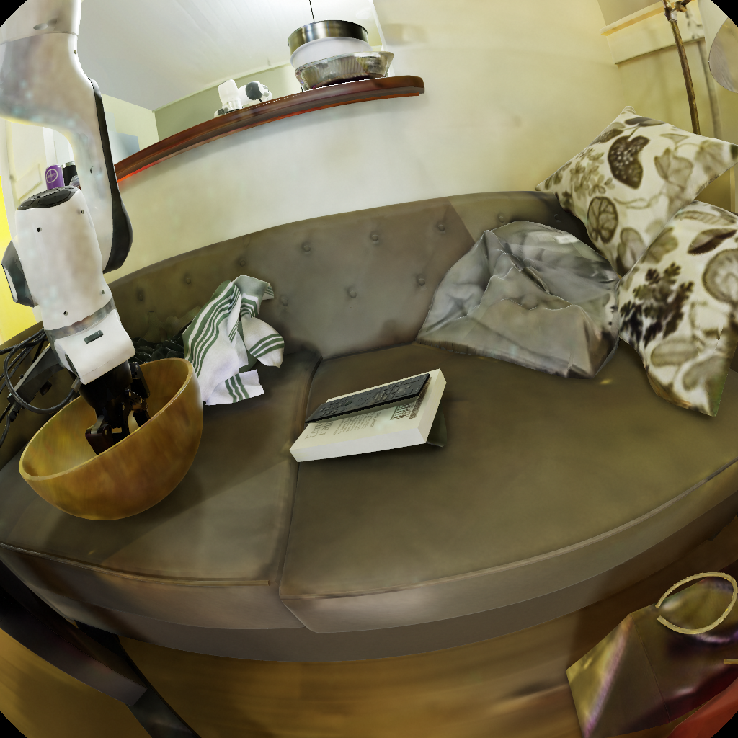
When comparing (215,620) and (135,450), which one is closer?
(135,450)

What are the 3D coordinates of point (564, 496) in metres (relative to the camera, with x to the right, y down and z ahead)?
(0.202, 0.132, 0.303)

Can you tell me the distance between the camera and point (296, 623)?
325 mm

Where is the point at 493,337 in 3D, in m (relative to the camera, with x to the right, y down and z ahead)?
(0.231, -0.058, 0.614)

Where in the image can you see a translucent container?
(348, 65)

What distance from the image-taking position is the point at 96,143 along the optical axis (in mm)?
243

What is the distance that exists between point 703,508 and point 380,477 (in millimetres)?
451

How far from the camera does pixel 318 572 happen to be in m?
0.292

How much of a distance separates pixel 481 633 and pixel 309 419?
0.421m

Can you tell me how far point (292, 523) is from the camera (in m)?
0.367

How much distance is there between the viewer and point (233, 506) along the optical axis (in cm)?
37.4

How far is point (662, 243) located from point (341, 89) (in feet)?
2.615

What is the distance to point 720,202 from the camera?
1.405ft

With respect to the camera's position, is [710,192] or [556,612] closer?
[556,612]

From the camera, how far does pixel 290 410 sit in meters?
0.567

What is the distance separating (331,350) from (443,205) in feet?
1.464

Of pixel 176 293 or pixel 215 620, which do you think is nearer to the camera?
pixel 215 620

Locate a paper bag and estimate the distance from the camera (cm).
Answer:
(655, 632), 21.9 cm

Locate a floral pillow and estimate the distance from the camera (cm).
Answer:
[683, 286], 37.2 cm

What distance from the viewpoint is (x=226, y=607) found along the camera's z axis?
11.82 inches
